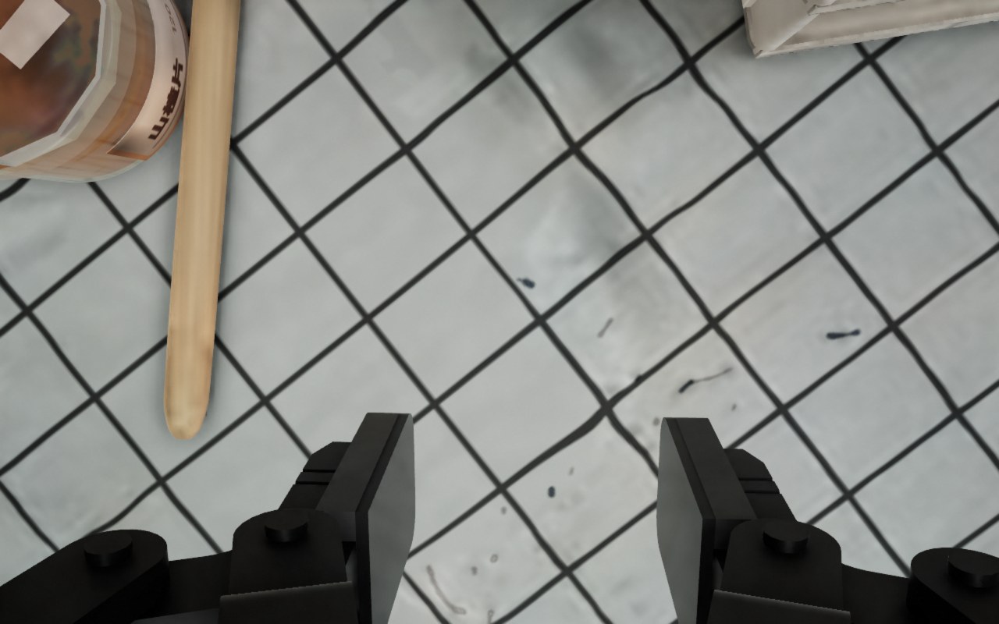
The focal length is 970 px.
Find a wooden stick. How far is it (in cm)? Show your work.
Pixel: (211, 68)
Edge pixels: (176, 217), (223, 220)
Span in pixels = √((223 - 176)² + (220 - 217)²) = 47 px
Physical span ≈ 1.5 cm
Depth = focal length × physical span / span in pixels = 970 × 1.5 / 47 = 31.0 cm
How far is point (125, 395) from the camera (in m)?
0.35
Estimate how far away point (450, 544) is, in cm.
34.8
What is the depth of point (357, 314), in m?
0.34
